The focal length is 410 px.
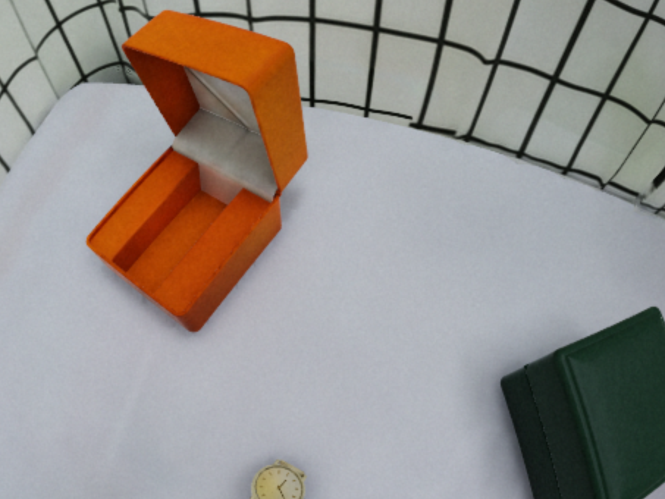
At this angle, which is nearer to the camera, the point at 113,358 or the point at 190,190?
the point at 113,358

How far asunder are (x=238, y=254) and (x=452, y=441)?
18.9 centimetres

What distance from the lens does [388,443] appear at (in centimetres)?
24.4

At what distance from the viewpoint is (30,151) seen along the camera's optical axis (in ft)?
1.091

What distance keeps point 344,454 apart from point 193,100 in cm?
27.4

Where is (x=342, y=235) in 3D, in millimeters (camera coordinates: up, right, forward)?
(11, 8, 315)

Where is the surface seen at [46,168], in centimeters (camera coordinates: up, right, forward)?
(8.5, -27.3, 32.7)

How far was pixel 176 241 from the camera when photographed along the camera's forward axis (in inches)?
11.49

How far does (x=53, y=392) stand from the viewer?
24.1 centimetres

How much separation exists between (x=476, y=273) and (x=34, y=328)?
35.1 centimetres

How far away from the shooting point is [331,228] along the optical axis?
1.041 feet

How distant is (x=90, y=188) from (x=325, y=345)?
0.820 ft

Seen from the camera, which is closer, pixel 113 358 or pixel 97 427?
pixel 97 427

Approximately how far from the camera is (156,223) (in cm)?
28.4

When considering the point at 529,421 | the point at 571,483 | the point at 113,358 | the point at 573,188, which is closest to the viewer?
the point at 571,483

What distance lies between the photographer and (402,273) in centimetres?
30.2

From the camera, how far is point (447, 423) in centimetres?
25.2
